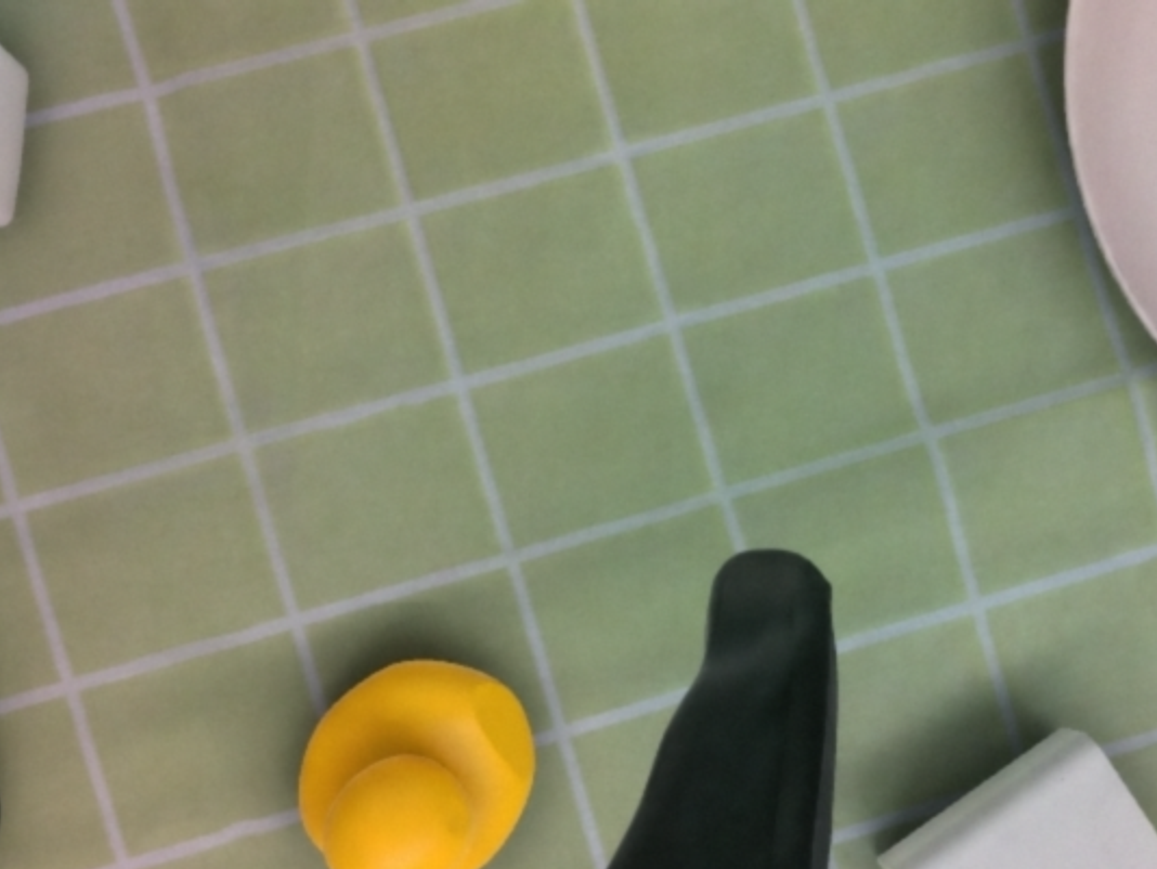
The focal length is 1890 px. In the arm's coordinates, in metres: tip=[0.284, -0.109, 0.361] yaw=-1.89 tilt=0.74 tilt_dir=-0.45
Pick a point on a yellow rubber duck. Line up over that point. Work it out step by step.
Yellow rubber duck: at (386, 770)
Going straight down, the gripper lands at: (668, 582)
Error right in the image ≈ -0.057 m
Error up in the image ≈ -0.037 m
Image right, in the arm's axes = (cos(yaw), sin(yaw)) = (cos(-1.89), sin(-1.89)) = (-0.314, -0.949)
Image up, in the arm's axes = (-sin(yaw), cos(yaw)) = (0.949, -0.314)
Move = error right × image right + error up × image up = -0.057 × (-0.314, -0.949) + (-0.037) × (0.949, -0.314) = (-0.017, 0.066) m
New position = tip + move = (0.284, -0.109) + (-0.017, 0.066) = (0.267, -0.043) m
Distance to move = √((-0.017)² + 0.066²) = 0.068 m
Lined up before moving (within 0.02 m)? 0.068 ≥ 0.02, so no
